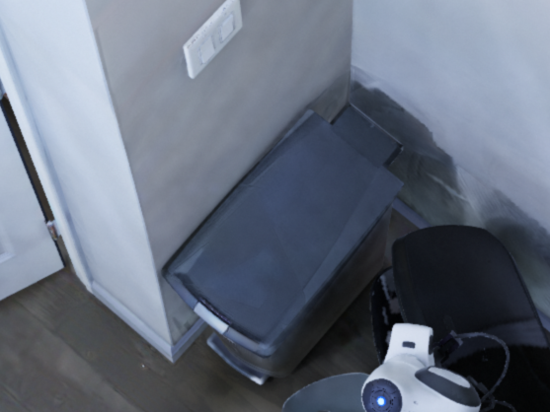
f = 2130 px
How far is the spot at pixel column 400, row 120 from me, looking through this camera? About 4.01 m
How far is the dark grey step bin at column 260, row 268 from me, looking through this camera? About 3.81 m
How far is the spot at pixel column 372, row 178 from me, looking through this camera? About 3.84 m
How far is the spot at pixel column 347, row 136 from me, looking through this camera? About 3.86 m
